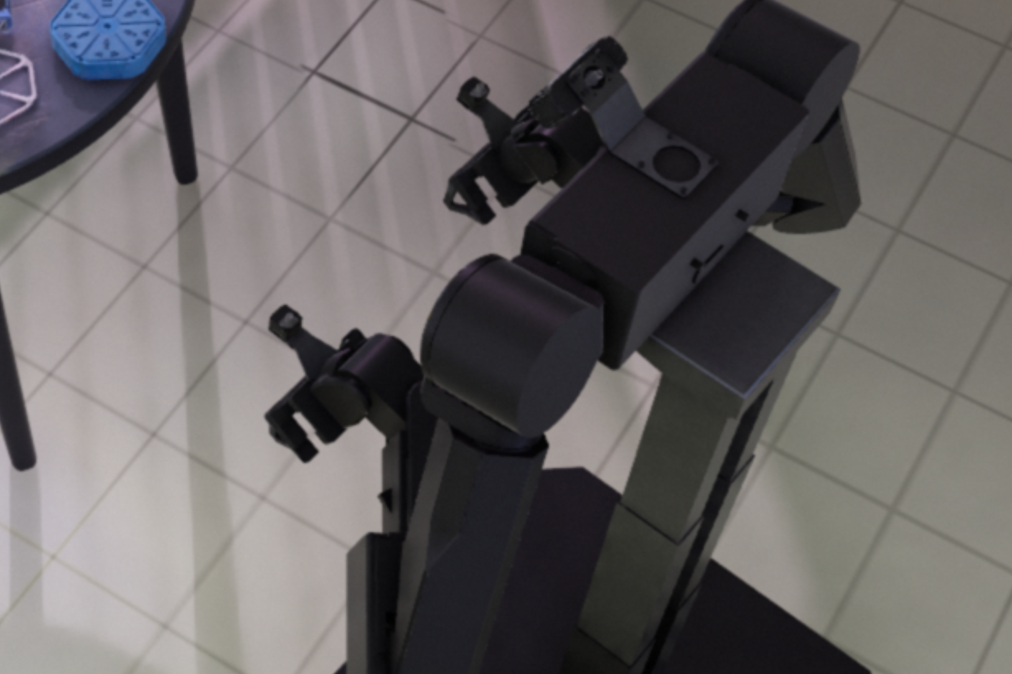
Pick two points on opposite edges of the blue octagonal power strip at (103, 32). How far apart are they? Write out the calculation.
True span ≈ 15.2 cm
Edges: (49, 32), (164, 32)
Span in pixels = 164 - 49 = 115 px
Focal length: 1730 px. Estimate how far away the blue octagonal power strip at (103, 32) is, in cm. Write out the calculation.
Distance = focal length · true span / span in pixels = 1730 · 15.2 / 115 = 228.7 cm
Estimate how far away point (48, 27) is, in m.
2.330
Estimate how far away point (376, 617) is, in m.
1.580
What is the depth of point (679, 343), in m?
1.502
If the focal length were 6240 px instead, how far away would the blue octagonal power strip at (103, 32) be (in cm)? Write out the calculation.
Distance = focal length · true span / span in pixels = 6240 · 15.2 / 115 = 824.8 cm
